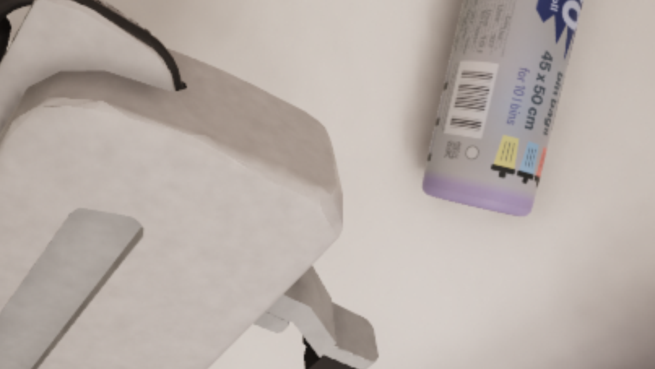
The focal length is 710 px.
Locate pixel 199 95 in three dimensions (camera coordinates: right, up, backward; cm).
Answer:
(-2.8, 2.0, -16.0)

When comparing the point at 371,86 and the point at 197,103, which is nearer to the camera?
the point at 197,103

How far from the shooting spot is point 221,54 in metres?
0.354

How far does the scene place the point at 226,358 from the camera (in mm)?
347

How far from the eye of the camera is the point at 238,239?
0.164 metres

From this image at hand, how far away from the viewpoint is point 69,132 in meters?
0.143

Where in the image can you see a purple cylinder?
[496, 147]

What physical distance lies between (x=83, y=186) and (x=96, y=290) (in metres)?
0.033

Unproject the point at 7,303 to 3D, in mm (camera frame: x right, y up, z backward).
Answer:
(-76, -28, -171)

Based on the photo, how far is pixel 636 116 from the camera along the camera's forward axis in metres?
0.309

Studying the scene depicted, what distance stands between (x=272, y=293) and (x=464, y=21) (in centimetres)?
16.4

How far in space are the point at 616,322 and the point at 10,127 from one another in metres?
0.260

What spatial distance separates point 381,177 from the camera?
1.094ft

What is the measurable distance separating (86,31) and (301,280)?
0.284 ft

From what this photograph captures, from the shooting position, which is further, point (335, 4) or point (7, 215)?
point (335, 4)

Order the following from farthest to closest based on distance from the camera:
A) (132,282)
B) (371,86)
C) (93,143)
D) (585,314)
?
(371,86) → (585,314) → (132,282) → (93,143)

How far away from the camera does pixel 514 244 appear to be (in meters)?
0.318

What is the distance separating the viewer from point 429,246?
12.86 inches
